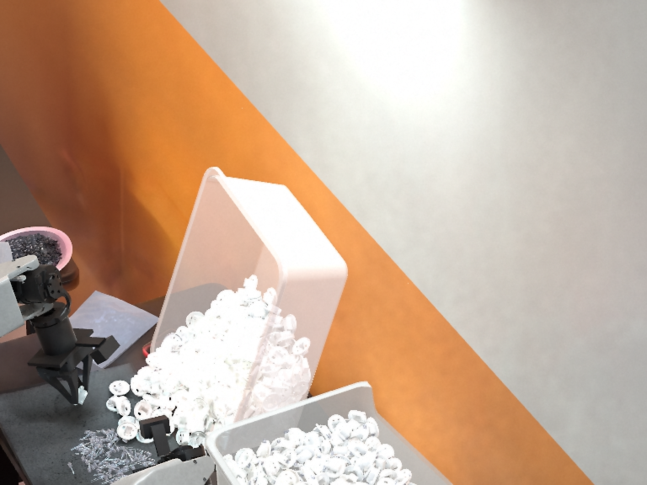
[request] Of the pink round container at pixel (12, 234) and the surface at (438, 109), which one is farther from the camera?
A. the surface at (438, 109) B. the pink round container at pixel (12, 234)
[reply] B
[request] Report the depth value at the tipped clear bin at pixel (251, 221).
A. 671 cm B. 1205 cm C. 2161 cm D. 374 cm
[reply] D
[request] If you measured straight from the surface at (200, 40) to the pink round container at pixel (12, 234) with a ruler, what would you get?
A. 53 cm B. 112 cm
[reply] A
